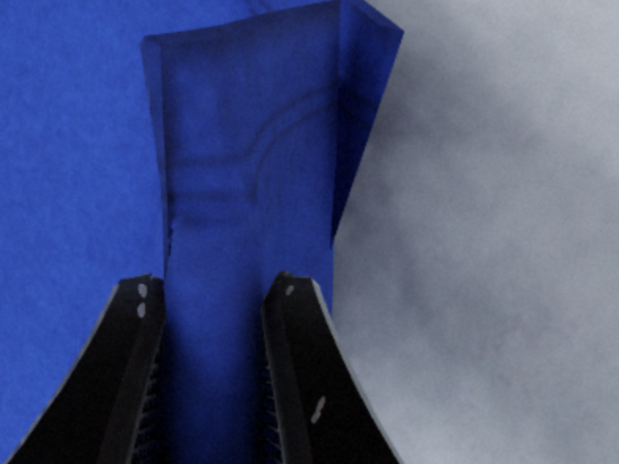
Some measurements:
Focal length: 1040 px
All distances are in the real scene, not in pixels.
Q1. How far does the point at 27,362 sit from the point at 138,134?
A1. Approximately 3.3 inches.

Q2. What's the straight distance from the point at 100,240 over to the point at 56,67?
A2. Approximately 2.0 inches.

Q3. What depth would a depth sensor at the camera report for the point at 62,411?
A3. Approximately 3.9 inches.

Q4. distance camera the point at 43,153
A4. Approximately 11.7 inches.

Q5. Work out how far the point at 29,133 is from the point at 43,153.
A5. Approximately 0.3 inches.

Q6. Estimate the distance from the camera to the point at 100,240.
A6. Approximately 11.5 inches.

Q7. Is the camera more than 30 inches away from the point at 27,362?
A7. No.

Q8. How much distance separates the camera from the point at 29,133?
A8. Approximately 11.8 inches.

